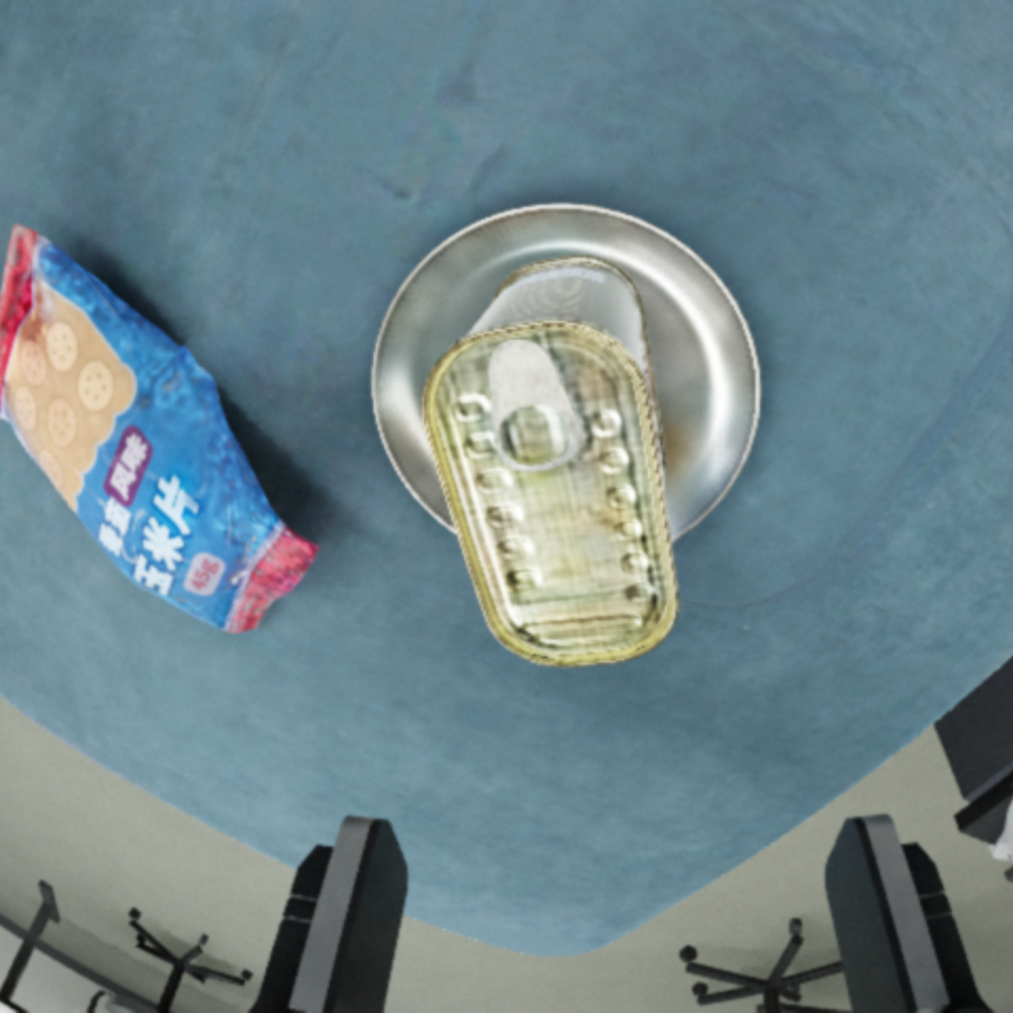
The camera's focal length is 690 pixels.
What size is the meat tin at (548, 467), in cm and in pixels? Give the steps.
True size ≈ 12.4 cm
Opposite edges: (518, 268), (578, 666)
Apparent size = √((578 − 518)² + (666 − 268)²) = 402 px
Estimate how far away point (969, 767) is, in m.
0.39
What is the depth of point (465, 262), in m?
0.22
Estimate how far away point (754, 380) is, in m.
0.23
